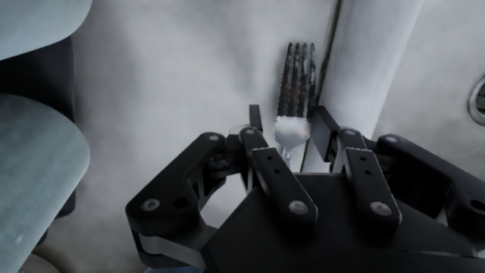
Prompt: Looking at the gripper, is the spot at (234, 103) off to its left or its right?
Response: Left.

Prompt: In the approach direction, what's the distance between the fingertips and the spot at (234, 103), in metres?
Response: Roughly 0.020 m.

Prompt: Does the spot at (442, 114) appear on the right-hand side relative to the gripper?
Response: Yes.

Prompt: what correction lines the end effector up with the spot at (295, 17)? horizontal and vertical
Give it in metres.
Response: 0.005 m to the right and 0.063 m up.

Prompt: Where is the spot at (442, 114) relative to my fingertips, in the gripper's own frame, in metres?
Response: 0.273 m to the right, 0.080 m down and 0.181 m forward.

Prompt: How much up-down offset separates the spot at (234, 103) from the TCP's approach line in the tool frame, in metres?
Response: 0.003 m up.

